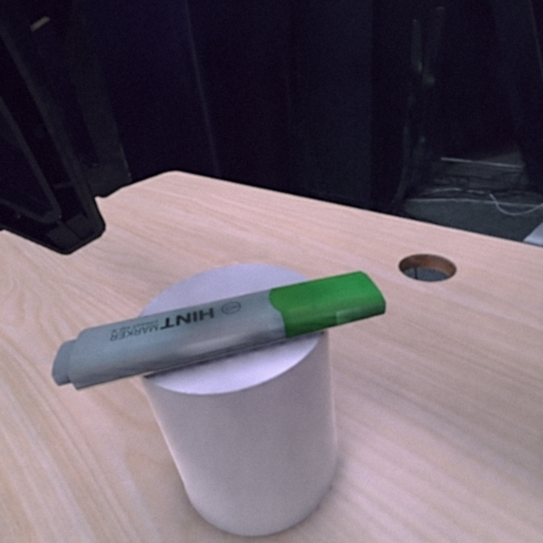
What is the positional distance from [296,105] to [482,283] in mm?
1691

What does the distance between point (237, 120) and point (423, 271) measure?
102.0 centimetres

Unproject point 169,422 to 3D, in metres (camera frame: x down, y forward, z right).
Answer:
(0.057, 0.142, -0.039)

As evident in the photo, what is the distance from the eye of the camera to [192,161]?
1.573 meters

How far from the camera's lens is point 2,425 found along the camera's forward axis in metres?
0.246

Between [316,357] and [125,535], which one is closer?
[316,357]

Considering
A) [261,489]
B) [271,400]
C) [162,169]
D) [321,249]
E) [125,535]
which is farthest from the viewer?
[162,169]

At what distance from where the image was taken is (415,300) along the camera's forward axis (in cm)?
30.2

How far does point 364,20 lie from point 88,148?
1.130 meters

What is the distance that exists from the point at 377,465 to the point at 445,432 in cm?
4.3

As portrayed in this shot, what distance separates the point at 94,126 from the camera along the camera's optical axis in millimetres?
138

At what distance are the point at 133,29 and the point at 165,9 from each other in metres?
0.133

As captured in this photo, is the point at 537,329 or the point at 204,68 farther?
the point at 204,68

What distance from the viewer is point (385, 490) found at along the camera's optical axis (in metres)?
0.182

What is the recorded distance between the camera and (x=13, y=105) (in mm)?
85

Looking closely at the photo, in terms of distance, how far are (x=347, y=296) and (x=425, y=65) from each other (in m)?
1.773

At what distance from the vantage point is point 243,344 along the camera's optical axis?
13.4 cm

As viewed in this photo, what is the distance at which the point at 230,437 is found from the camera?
0.442 ft

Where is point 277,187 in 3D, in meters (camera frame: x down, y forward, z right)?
(-0.400, 1.780, 0.026)

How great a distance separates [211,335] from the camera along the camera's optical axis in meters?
0.131

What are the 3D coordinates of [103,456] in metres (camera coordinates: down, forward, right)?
(0.107, 0.217, -0.097)

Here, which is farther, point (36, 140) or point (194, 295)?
point (194, 295)

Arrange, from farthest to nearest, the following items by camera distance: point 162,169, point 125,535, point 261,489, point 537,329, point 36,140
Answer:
point 162,169, point 537,329, point 125,535, point 261,489, point 36,140
